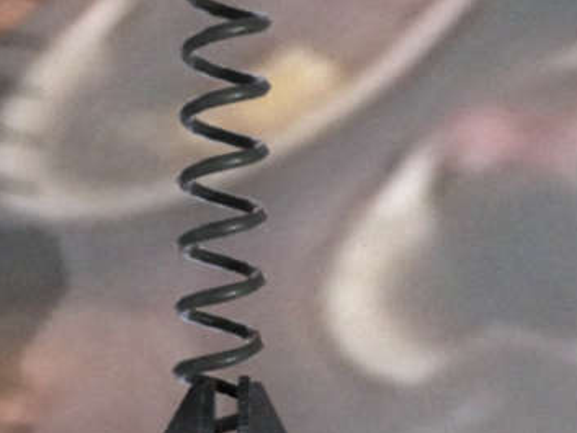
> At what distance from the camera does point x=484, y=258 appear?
171 mm.
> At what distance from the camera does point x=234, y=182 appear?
169 mm.
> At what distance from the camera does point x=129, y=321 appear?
169 mm.
